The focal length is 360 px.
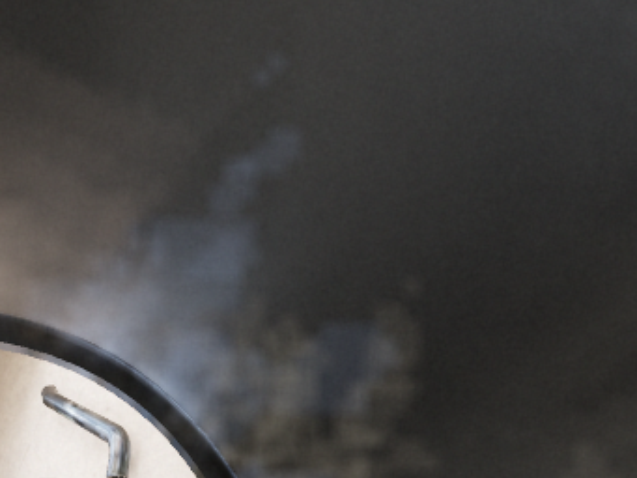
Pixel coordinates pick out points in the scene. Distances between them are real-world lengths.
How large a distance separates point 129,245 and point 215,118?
0.030m

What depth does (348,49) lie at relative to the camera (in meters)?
0.078

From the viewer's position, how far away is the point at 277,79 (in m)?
0.073

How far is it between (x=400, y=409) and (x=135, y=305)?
0.196 ft

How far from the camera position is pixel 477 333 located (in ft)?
0.246

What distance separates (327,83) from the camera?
0.078m

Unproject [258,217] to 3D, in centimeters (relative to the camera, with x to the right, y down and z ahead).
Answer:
(-1.5, -0.4, 7.9)

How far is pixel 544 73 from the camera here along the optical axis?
0.088 metres

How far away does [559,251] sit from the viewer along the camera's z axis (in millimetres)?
77

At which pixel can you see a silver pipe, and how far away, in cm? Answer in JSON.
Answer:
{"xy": [99, 424], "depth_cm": 136.8}

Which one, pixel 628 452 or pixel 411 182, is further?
pixel 411 182

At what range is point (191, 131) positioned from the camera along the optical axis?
0.220 ft

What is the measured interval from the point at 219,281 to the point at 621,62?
81mm

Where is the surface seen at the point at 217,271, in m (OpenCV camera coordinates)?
(-0.025, 0.008, 0.079)

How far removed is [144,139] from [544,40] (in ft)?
0.248

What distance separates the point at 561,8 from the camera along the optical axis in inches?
3.60

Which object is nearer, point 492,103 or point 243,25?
point 243,25
